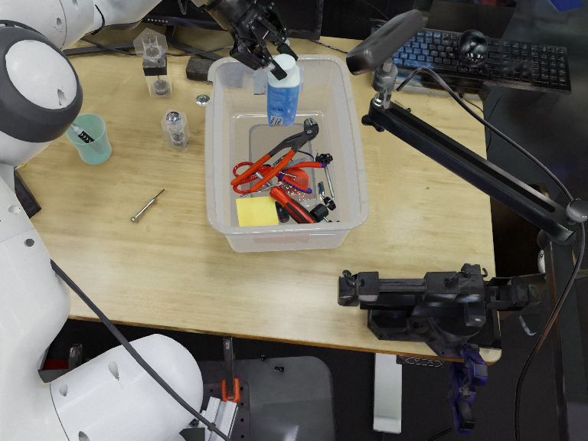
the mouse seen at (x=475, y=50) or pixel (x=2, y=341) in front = pixel (x=2, y=341)
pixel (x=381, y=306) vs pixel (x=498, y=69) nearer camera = pixel (x=381, y=306)
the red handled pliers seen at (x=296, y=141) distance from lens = 1.19 metres
